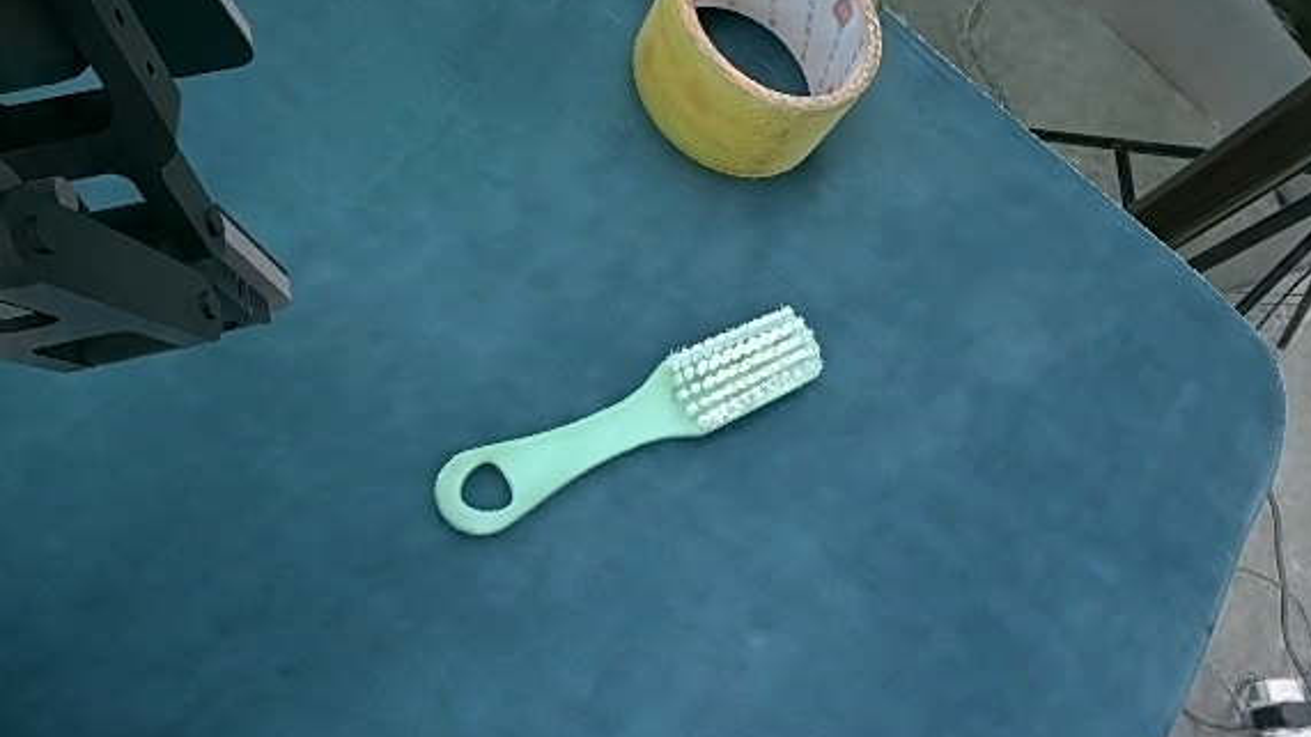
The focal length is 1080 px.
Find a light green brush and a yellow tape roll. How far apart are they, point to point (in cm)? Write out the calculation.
Light green brush: pixel (678, 398), depth ≈ 41.1 cm
Yellow tape roll: pixel (747, 115), depth ≈ 41.8 cm
Difference in the image plane ≈ 11.3 cm
Depth difference = 41.8 − 41.1 = 0.7 cm
Total distance = √(difference in the image plane² + depth difference²) = √(11.3² + 0.7²) = 11.3 cm
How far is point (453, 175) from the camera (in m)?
0.41
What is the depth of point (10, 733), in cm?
30.4
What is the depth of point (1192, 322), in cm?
54.3
